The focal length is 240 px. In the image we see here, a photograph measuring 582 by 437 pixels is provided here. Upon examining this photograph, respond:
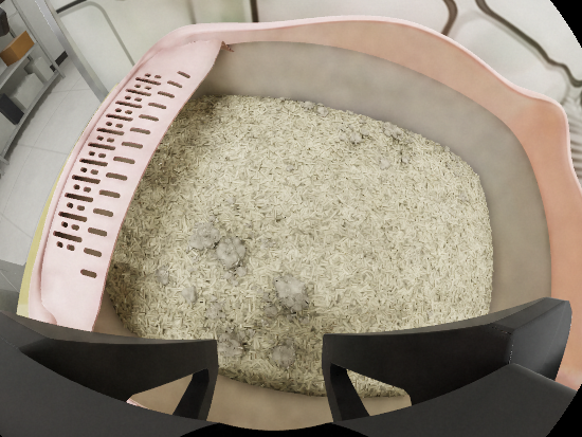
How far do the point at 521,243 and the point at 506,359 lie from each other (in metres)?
0.286

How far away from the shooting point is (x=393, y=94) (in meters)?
0.216

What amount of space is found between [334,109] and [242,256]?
0.193 metres

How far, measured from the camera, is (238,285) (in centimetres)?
19.1

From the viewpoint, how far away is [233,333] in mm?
175

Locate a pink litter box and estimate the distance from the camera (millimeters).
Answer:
(353, 55), 184 millimeters

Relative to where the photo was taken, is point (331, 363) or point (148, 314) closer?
point (331, 363)

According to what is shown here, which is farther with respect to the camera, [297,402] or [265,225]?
[265,225]

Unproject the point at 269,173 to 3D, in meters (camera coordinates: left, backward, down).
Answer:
(0.020, -0.222, -0.043)

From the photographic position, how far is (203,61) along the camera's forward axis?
0.571ft

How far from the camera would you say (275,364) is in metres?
0.173

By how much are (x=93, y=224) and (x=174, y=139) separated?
5.47 inches

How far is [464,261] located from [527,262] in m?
0.078

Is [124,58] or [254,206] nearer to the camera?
[254,206]

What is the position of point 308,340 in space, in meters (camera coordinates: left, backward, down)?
(-0.016, -0.183, 0.101)

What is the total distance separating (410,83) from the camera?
0.641 ft

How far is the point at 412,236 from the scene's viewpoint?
0.717 feet

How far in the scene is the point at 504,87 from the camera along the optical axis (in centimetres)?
13.6
